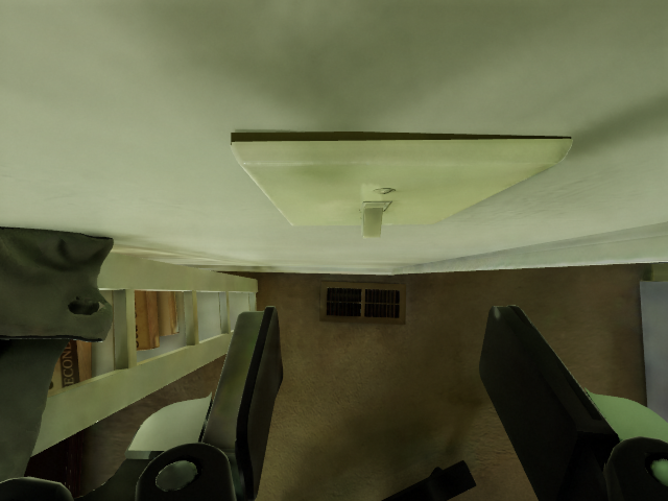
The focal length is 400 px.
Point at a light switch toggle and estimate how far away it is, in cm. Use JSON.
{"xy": [372, 230], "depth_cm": 15.7}
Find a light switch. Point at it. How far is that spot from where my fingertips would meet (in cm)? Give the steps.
Where the fingertips would meet: pixel (382, 318), depth ~ 10.1 cm
Light switch: pixel (476, 169), depth ~ 9.8 cm
Forward = object depth - fingertip depth = 9.8 - 10.1 = -0.3 cm
Right of the fingertips ~ 2.3 cm
Down from the fingertips ~ -3.7 cm
Total distance = sqrt(forward**2 + right**2 + down**2) = sqrt((-0.3)**2 + 2.3**2 + (-3.7)**2) = 4.4 cm
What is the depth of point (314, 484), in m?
1.284
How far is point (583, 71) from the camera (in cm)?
6.3
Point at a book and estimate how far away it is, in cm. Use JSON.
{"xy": [164, 305], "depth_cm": 70.1}
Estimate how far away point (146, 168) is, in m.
0.127
